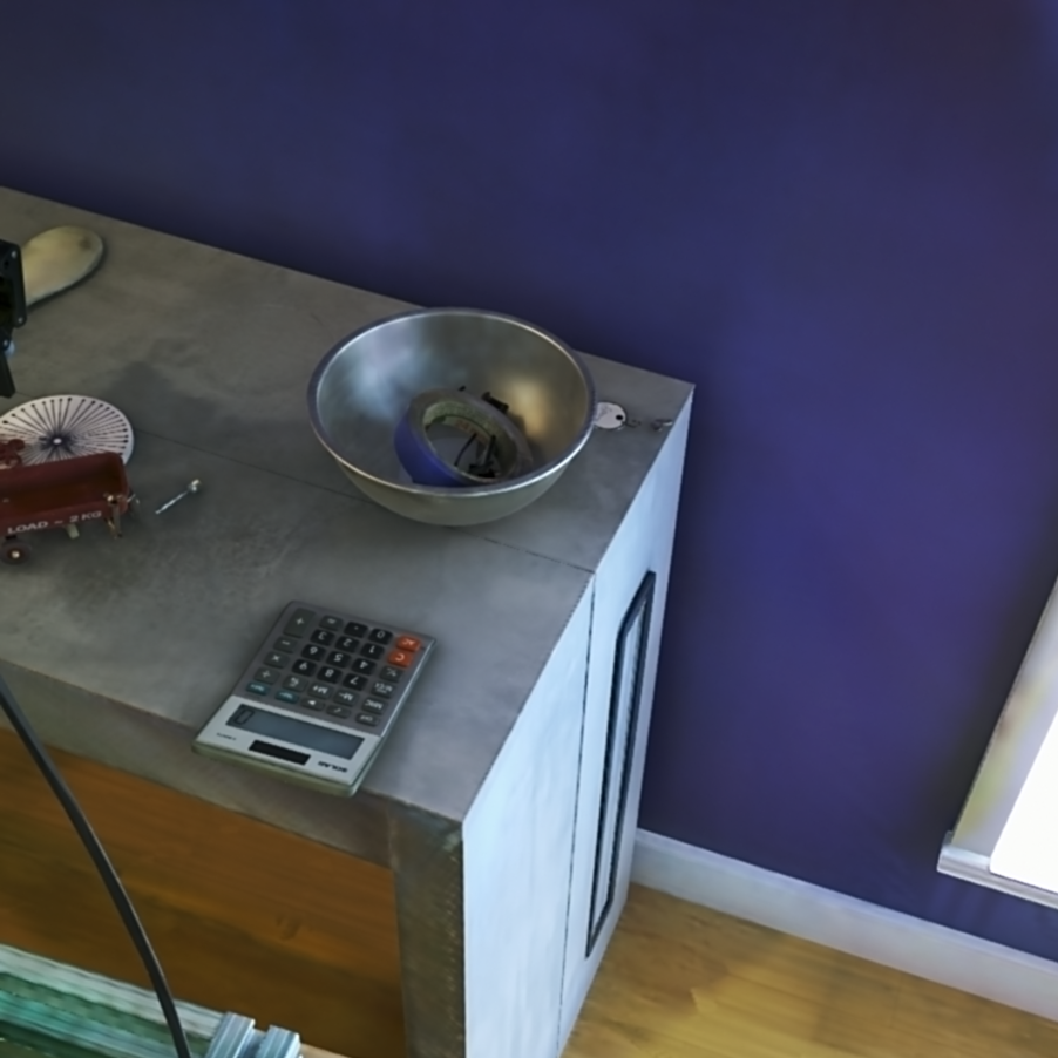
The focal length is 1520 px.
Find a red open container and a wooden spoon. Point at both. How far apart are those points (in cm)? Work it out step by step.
Red open container: at (28, 507), depth: about 101.8 cm
Wooden spoon: at (68, 253), depth: about 124.7 cm
Gap across the image: about 22.8 cm
Depth gap = 124.7 - 101.8 = 22.9 cm
Distance = sqrt(gap across the image^2 + depth gap^2) = sqrt(22.8^2 + 22.9^2) = 32.3 cm
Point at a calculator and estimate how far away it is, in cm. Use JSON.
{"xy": [334, 667], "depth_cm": 95.6}
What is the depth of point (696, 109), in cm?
105.8
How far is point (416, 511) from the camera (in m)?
1.013
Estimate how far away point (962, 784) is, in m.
1.469
